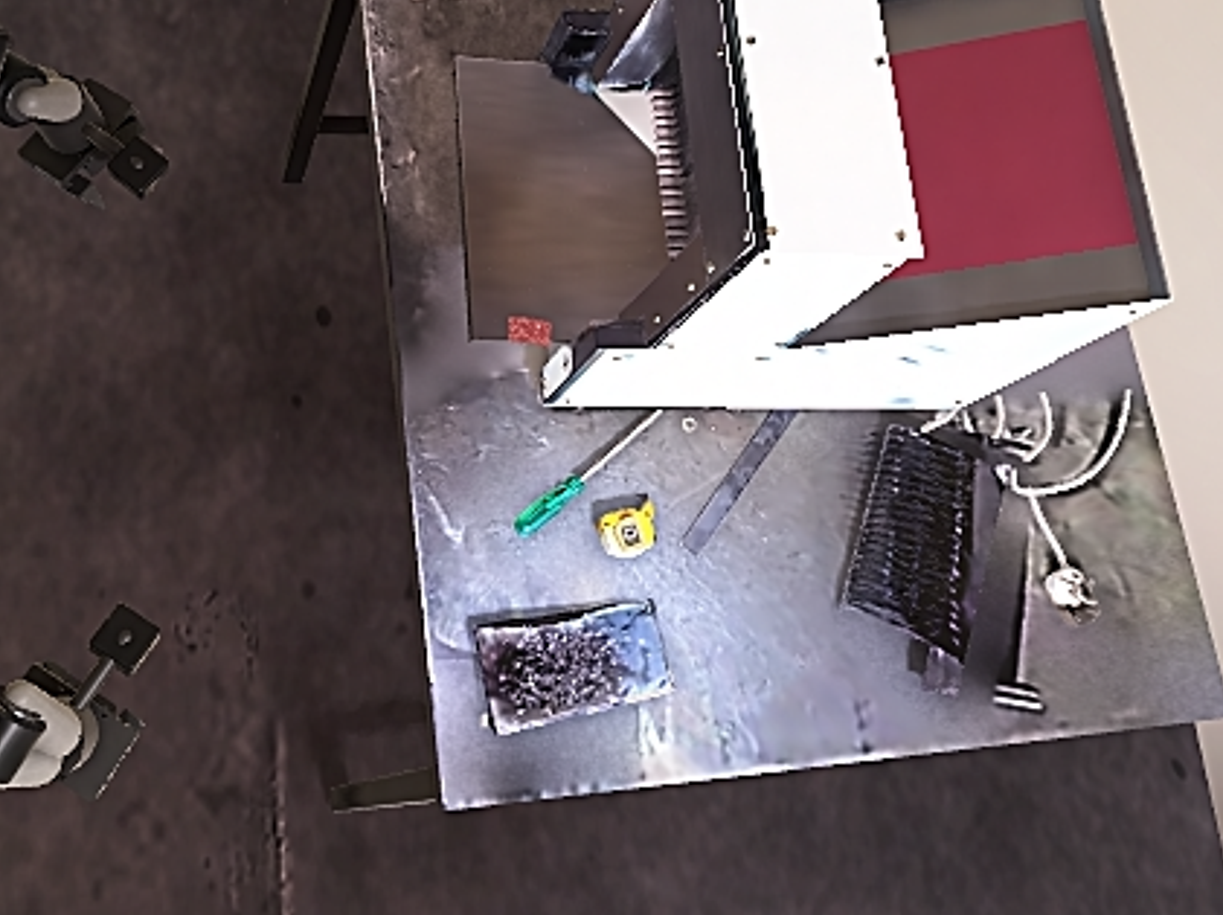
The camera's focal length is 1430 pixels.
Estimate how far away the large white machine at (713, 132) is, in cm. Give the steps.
Physical size ~ 68.9 cm
Edge pixels: (456, 132), (1132, 132)
Apparent size = 1132 - 456 = 676 px
Depth = focal length * physical size / apparent size = 1430 * 68.9 / 676 = 145.8 cm
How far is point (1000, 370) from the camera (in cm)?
156.0
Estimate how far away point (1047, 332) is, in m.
1.440
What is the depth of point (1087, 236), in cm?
141.9
